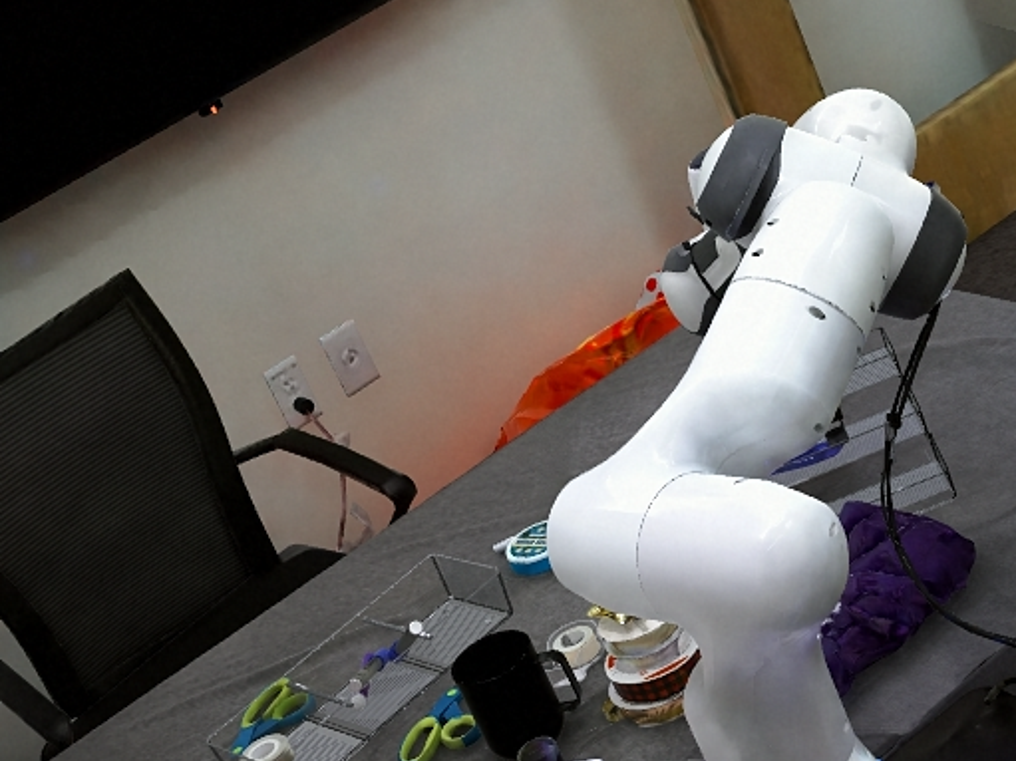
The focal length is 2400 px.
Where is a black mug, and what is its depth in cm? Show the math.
Position in the image: (509, 712)
Edge pixels: (471, 714), (568, 665)
Apparent span = sqrt((568 - 471)^2 + (714 - 665)^2) = 109 px
Physical span ≈ 10.4 cm
Depth = focal length * physical span / apparent span = 2400 * 10.4 / 109 = 229.0 cm
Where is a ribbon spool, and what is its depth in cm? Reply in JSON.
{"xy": [675, 706], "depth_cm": 226.6}
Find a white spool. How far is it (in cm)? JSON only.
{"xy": [639, 664], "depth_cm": 227.1}
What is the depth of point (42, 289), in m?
3.825
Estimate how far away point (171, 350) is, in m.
3.416
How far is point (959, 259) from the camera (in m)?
1.875
